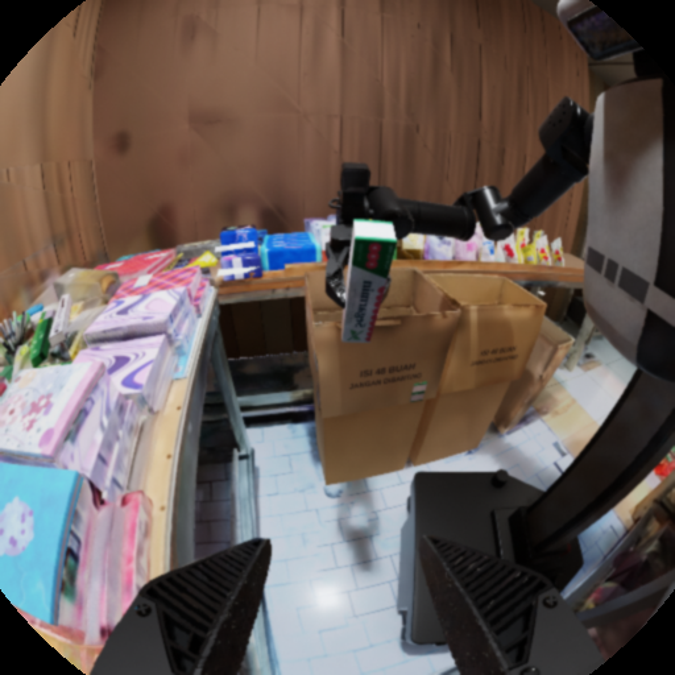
> Determine the distance from the toothpaste box at pixel <364, 313> to the notebook pack at pixel <71, 452>.
~40.2 centimeters.
> Depth of the notebook pack at pixel <71, 452> from the viewer?
~20.3 centimeters.
> Quick one: depth of the point at <141, 553>?
~20.0 centimeters.
> Of the two, the point at <607, 323> and the plastic-wrapped pack at pixel <179, 338>, which is closest to the camera?
The point at <607, 323>.
> What distance separates the toothpaste box at pixel <364, 313> from the camera?
~38.0 centimeters.
> Would you say the point at <298, 248> or the point at <528, 273> is farther from the camera?
The point at <528, 273>.
> Tell me if the point at <458, 351> is farther away than the point at <201, 570>. (Y/N)
Y.
> What's the camera's distance to the point at <173, 328>?
~51.1 centimeters.
